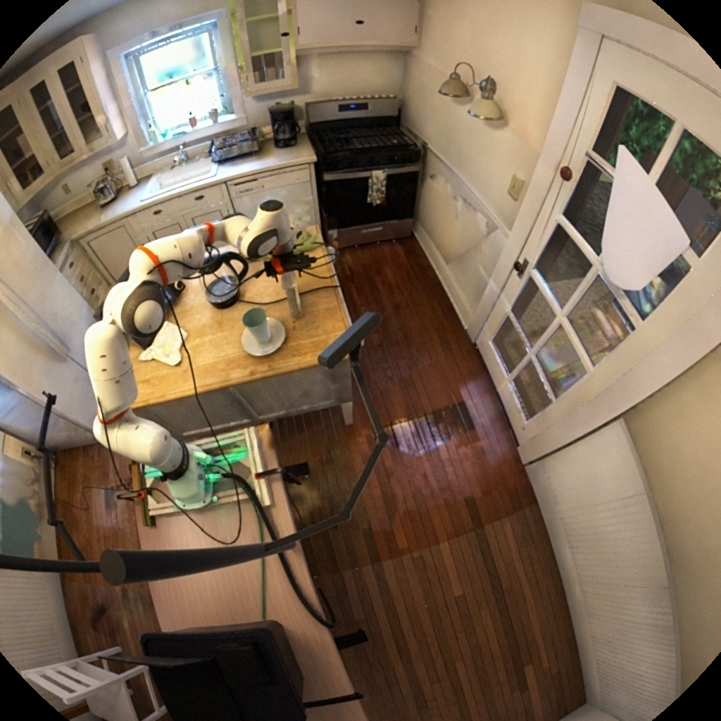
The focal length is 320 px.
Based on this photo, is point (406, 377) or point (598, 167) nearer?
point (598, 167)

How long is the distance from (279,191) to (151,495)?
83.71 inches

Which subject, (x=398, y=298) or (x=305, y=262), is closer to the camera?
(x=305, y=262)

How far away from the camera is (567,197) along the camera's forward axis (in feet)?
3.36

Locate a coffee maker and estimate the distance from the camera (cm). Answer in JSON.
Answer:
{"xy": [277, 114], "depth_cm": 180.7}

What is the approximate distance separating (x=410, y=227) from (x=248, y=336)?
204.8 cm

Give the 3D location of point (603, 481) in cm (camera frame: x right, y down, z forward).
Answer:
(113.8, 57.0, 112.1)

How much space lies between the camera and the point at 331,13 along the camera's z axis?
46.77 inches

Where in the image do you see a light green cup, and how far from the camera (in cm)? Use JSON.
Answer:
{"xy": [258, 317], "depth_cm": 111.8}

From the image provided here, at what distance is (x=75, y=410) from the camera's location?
57.59 inches

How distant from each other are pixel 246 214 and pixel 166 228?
2.186ft

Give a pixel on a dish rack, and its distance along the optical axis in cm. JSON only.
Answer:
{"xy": [250, 146], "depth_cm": 190.6}

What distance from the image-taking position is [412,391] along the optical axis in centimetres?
205.2

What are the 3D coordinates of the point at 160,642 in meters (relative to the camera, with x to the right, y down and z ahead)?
(-0.548, 0.771, 0.502)

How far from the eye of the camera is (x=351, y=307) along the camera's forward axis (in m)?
2.39

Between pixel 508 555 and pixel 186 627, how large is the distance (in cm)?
169.9

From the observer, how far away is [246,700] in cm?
44.4

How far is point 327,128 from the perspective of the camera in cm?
217.1

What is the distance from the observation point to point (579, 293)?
44.29 inches

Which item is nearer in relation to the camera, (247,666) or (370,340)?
(247,666)
